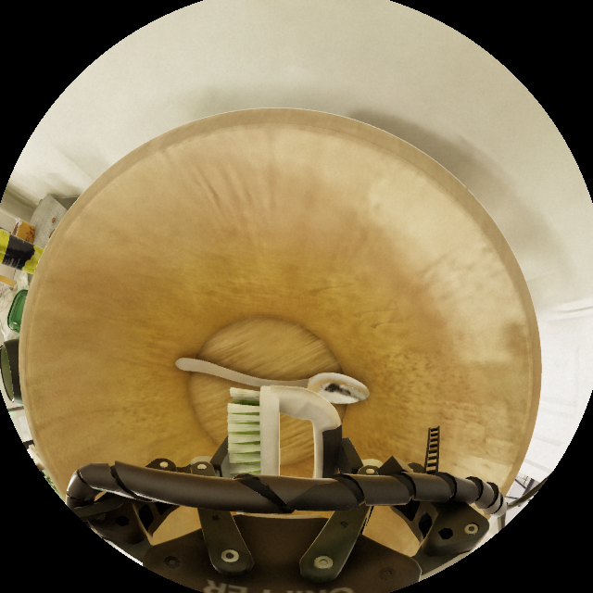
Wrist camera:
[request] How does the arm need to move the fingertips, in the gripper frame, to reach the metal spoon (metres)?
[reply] 0.056 m to the right, 0.026 m up and 0.043 m forward in the gripper frame.
